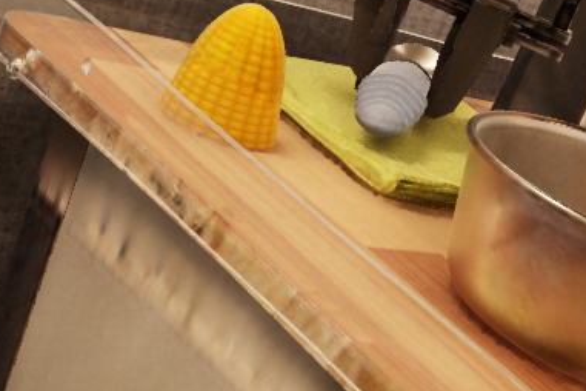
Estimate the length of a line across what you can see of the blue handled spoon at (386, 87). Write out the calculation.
True size ≈ 2.3 cm
Edge pixels: (361, 82), (425, 96)
Apparent size = √((425 − 361)² + (96 − 82)²) = 66 px
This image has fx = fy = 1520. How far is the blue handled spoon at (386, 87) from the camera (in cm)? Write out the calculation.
Depth = focal length × true size / apparent size = 1520 × 2.3 / 66 = 53.0 cm
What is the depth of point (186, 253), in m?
0.46
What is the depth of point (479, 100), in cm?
69.7
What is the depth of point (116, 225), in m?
0.49
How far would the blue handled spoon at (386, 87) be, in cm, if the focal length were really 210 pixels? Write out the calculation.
Depth = focal length × true size / apparent size = 210 × 2.3 / 66 = 7.3 cm
